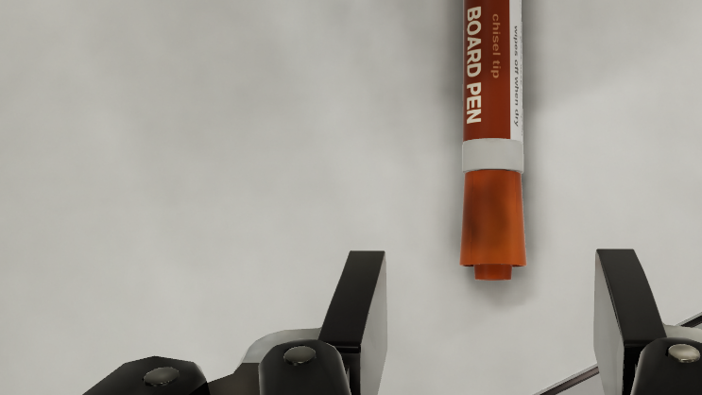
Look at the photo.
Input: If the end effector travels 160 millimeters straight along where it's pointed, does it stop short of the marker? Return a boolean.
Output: False
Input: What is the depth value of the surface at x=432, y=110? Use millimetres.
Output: Approx. 278 millimeters.
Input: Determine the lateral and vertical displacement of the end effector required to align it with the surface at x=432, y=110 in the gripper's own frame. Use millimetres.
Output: Go 17 millimeters to the left and 10 millimeters up.
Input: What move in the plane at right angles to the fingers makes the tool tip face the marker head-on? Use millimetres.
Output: Right by 1 millimeter, then up by 16 millimeters.
